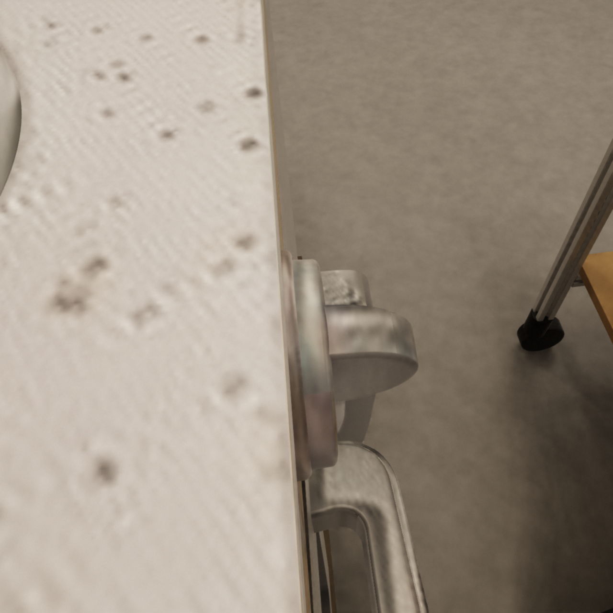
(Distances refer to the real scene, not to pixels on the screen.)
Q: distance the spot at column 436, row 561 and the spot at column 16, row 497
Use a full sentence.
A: A string stretched from the spot at column 436, row 561 to the spot at column 16, row 497 would measure 64.2 cm.
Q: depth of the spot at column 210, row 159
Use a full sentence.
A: Seen from the camera, the spot at column 210, row 159 lies at a depth of 10.3 cm.
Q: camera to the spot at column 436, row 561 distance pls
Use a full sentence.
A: The range from the camera to the spot at column 436, row 561 is 63.5 cm.
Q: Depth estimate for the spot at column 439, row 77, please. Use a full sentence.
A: The estimated depth of the spot at column 439, row 77 from the camera is 111.5 cm.
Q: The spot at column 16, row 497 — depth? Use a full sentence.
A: From the lens, the spot at column 16, row 497 is about 7.0 cm away.
